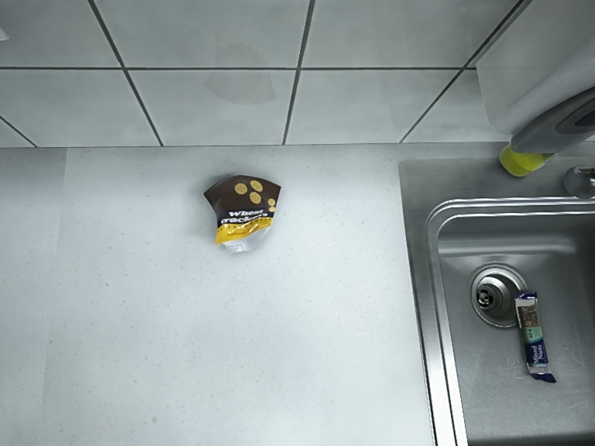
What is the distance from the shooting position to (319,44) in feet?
1.351

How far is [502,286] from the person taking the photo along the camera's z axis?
2.636 feet

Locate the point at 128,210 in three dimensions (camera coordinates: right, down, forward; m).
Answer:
(-0.269, -0.019, 0.582)

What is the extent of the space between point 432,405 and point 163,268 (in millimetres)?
445

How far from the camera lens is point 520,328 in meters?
0.753

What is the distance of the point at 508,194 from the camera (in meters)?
0.668

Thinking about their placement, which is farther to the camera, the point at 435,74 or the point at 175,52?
the point at 435,74

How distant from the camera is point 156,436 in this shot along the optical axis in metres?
0.510

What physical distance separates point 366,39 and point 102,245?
18.34 inches

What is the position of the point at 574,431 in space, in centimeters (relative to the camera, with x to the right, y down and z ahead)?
(48.8, 37.0, 71.2)

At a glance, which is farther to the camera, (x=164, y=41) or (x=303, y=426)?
(x=303, y=426)

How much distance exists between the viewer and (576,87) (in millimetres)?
366

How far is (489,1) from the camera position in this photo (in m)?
0.378

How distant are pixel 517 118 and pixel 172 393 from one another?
0.553 meters

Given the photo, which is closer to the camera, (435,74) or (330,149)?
(435,74)

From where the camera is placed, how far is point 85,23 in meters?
0.353

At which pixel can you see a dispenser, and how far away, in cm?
(579, 111), 38.2 cm

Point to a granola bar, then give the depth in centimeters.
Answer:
(526, 305), 74.9 centimeters

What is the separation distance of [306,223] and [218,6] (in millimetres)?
346
